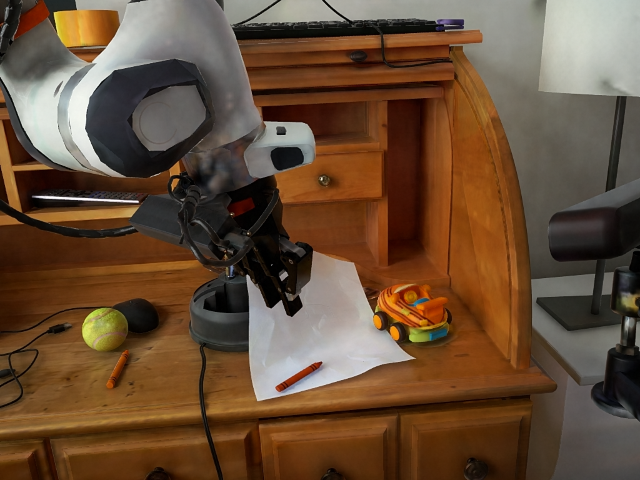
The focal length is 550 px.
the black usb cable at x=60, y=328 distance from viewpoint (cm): 86
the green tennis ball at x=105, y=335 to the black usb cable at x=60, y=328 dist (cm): 14
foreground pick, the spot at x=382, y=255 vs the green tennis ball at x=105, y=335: green tennis ball at x=105, y=335
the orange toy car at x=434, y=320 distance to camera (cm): 77
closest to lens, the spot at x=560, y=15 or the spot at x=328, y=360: spot at x=328, y=360
